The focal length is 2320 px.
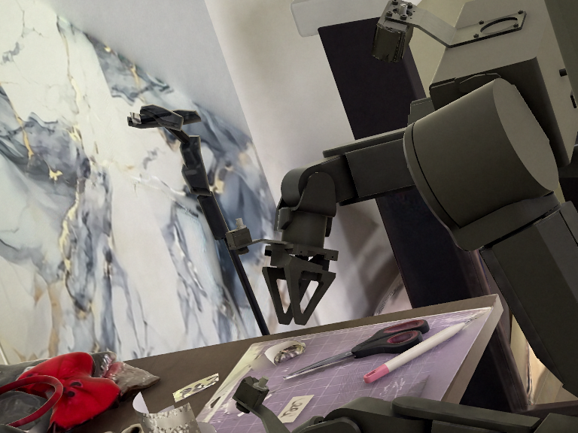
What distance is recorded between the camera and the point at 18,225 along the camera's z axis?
3406 mm

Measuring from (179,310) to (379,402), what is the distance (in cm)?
149.9

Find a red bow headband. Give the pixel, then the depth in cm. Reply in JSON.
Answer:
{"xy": [77, 395], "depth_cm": 303.0}

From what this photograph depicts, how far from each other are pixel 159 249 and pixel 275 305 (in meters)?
0.76

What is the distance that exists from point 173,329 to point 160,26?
527 millimetres

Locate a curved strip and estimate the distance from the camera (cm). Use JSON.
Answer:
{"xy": [278, 346], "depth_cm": 301.6}

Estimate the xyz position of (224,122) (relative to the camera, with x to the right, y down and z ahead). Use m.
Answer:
(-0.114, -0.165, 4.095)

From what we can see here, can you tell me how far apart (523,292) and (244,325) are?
1.86 m

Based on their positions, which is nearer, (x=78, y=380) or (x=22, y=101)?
(x=78, y=380)

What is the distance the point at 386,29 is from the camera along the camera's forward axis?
2.36 meters

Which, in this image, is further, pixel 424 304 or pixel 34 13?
pixel 424 304

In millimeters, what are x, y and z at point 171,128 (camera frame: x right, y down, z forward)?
(-175, -130, 3446)

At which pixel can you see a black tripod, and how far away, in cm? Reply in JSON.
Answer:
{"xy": [215, 217], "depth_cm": 351.4}

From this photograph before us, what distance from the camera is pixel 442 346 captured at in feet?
9.52

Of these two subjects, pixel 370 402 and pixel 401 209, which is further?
pixel 401 209

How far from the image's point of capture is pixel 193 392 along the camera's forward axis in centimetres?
303.2

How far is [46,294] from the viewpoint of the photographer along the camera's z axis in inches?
135.64

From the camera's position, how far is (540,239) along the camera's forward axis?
2.18 metres

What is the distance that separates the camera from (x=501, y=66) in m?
2.26

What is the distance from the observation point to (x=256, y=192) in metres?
4.17
